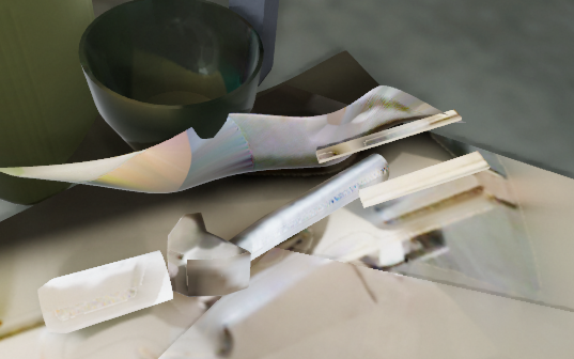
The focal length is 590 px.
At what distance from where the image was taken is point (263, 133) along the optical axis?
55.6 centimetres

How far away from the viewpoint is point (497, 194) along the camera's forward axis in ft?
2.117

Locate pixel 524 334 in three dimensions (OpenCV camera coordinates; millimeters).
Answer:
(218, 143, 528)

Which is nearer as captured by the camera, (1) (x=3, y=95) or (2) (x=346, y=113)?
(1) (x=3, y=95)

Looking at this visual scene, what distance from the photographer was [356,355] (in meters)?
0.502

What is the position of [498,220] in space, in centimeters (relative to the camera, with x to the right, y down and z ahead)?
(22.8, 4.4, 62.1)

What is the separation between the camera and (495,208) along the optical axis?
2.073 feet

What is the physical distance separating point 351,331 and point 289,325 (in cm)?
5.5

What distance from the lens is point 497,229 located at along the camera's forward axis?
614 millimetres

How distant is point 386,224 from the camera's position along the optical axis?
604 millimetres

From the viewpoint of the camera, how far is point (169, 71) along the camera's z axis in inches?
24.76

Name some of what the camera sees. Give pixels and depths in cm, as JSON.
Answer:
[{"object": "small white block", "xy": [74, 292], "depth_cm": 47.7}, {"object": "dark green bowl", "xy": [142, 43], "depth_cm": 60.1}]

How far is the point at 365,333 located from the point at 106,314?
21.9cm

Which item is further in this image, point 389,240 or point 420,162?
point 420,162

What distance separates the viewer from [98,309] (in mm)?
481

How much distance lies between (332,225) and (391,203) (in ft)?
0.241

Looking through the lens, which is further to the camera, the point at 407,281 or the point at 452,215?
the point at 452,215

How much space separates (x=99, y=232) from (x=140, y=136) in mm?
110
